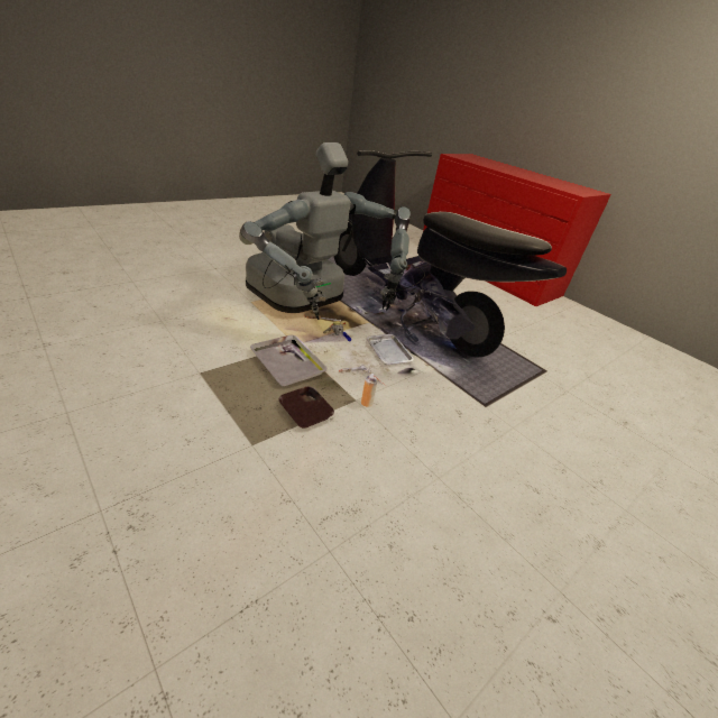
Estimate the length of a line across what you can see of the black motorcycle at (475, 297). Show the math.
Actual span ≈ 78.9 cm
Endpoints: (460, 351), (497, 226)
Span in the image = √((497 - 460)² + (351 - 226)²) = 130 px
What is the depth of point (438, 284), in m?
2.596
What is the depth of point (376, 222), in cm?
301.1
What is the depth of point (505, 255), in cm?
222.2
